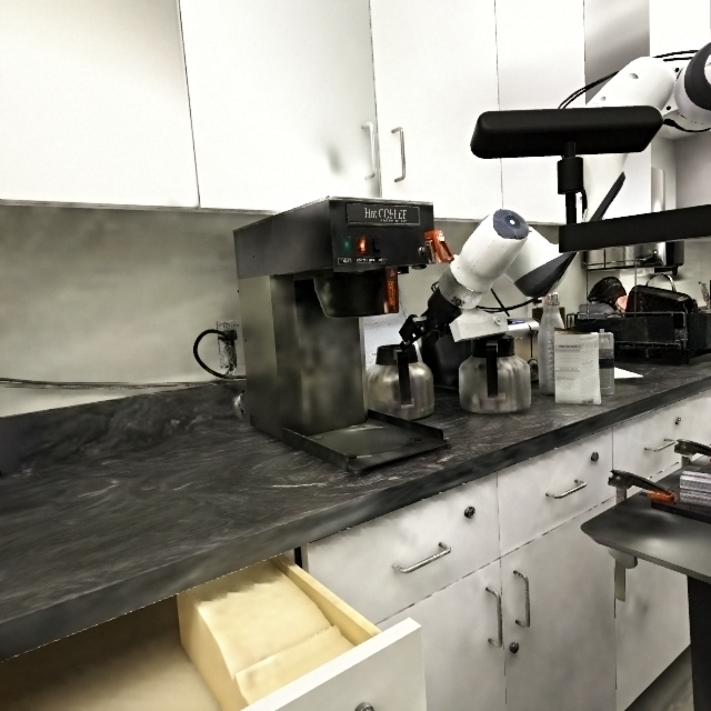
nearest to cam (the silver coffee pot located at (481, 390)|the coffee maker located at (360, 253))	coffee maker
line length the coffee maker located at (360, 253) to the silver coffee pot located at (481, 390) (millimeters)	493
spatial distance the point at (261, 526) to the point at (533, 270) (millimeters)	635
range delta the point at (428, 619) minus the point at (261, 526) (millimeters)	180
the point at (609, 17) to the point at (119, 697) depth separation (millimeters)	953
